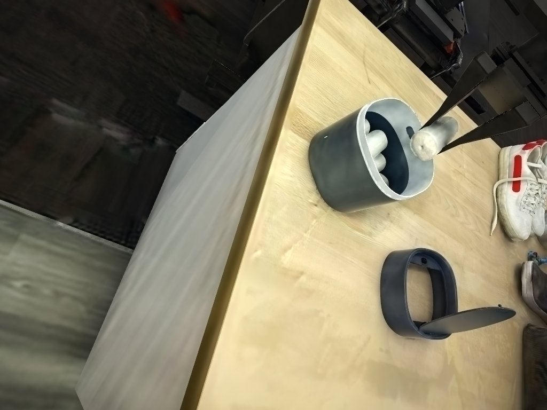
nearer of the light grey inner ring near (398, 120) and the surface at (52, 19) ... The light grey inner ring near (398, 120).
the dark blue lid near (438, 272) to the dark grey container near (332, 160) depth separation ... 0.129 metres.
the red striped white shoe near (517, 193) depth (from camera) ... 0.787 metres.
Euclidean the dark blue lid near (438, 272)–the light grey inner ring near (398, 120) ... 0.266 metres.
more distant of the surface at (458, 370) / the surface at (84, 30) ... The surface at (84, 30).
